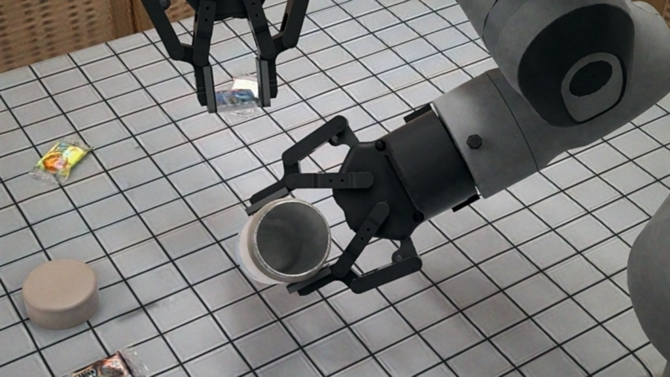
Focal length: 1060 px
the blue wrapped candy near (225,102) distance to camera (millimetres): 838
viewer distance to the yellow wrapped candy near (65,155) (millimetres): 1080
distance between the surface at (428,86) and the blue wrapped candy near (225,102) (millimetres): 410
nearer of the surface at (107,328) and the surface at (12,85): surface at (107,328)
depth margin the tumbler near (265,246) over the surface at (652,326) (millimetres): 434
